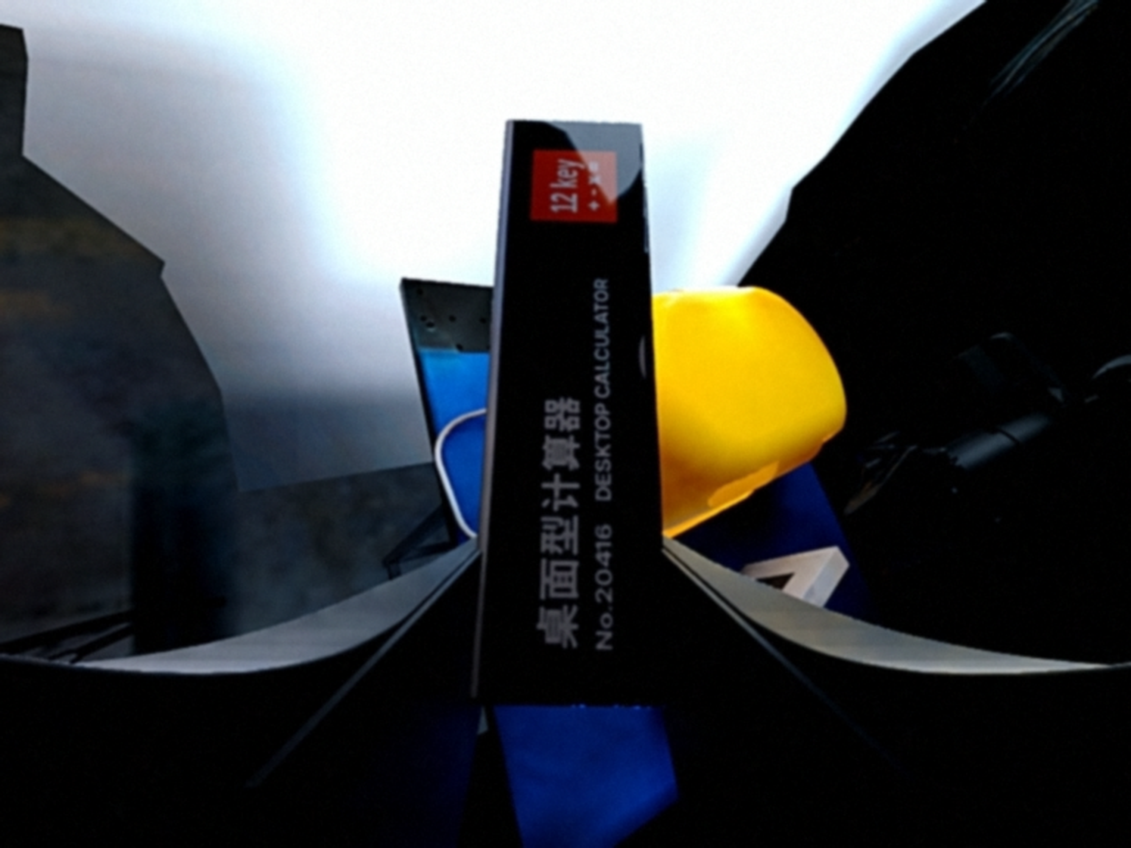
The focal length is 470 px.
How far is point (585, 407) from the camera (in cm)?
9.8
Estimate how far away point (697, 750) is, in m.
0.072
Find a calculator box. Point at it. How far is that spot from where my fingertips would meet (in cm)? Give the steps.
Where the fingertips would meet: pixel (566, 538), depth: about 11.9 cm
Calculator box: pixel (545, 379), depth: about 10.0 cm
Ahead = object depth - fingertip depth = 10.0 - 11.9 = -1.9 cm
Right of the fingertips: about -0.5 cm
Down from the fingertips: about -3.9 cm
Distance = sqrt(ahead^2 + right^2 + down^2) = sqrt((-1.9)^2 + (-0.5)^2 + (-3.9)^2) = 4.4 cm
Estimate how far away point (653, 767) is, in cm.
34.8
